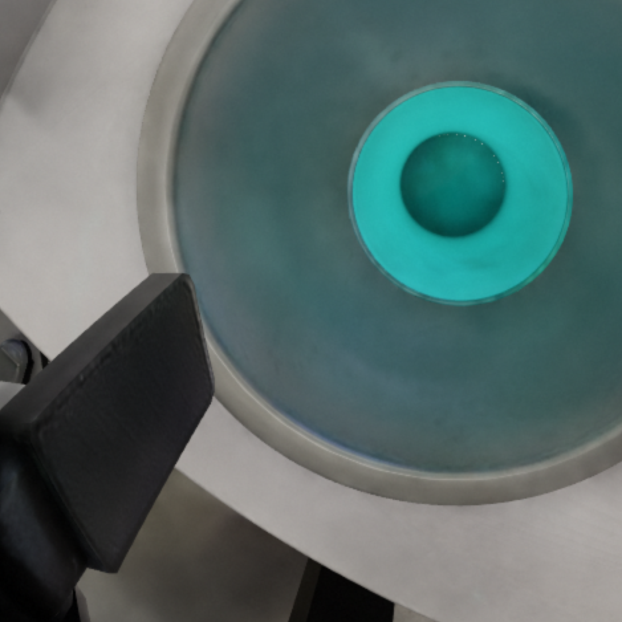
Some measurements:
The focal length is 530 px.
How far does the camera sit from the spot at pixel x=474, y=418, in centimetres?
around 14.6 cm
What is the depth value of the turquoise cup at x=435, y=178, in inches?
around 6.5 in
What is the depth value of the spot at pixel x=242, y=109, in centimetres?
around 14.0 cm
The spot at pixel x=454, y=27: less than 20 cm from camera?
yes
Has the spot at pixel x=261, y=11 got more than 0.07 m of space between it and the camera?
yes
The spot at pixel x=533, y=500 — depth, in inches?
around 5.1 in
